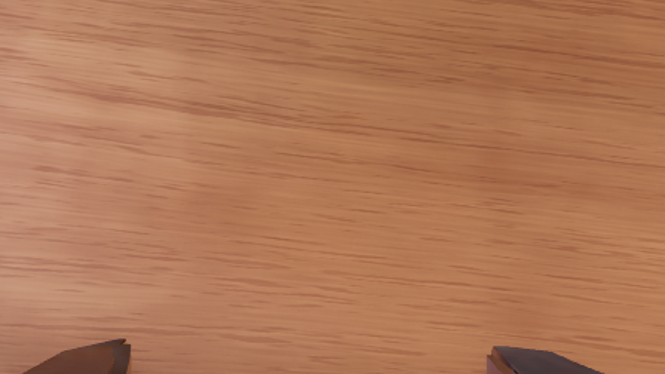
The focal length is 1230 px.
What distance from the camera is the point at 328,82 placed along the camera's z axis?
255 millimetres

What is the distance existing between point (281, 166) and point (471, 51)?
4.6 cm

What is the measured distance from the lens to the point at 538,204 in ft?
0.847

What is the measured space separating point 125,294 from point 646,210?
0.110 meters

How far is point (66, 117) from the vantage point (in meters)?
0.254

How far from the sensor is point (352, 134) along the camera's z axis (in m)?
0.256

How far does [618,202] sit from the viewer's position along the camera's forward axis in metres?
0.259

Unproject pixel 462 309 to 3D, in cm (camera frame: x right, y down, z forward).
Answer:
(2.7, 2.6, 26.0)

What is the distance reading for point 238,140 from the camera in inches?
10.05

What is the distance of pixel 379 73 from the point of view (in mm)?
255

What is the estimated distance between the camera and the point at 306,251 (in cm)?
25.8

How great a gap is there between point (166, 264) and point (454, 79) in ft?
0.234

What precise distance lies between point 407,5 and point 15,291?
101mm

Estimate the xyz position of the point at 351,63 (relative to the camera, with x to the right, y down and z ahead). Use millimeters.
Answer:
(4, -26, 255)

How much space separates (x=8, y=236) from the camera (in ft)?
0.839

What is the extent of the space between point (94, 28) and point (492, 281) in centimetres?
9.8

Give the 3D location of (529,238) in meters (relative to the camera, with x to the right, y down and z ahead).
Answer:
(0.041, 0.011, 0.259)
